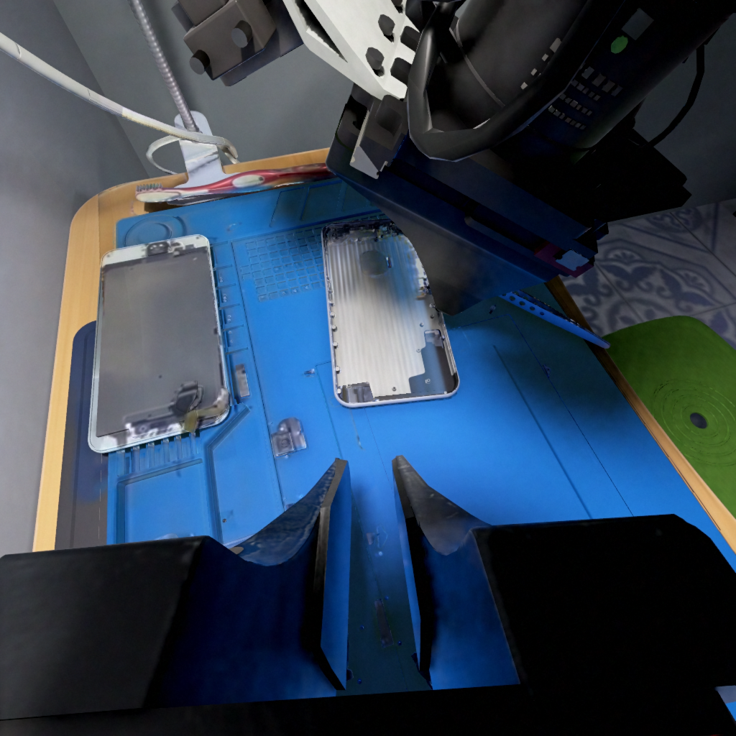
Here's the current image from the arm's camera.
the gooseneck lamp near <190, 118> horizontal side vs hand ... left
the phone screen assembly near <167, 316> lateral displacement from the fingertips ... 12.4 cm to the left
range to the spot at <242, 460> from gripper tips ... 10.0 cm
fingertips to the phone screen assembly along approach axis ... 12.2 cm
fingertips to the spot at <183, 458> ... 11.8 cm
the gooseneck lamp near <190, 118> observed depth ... 31.1 cm
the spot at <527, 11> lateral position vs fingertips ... 4.0 cm to the right
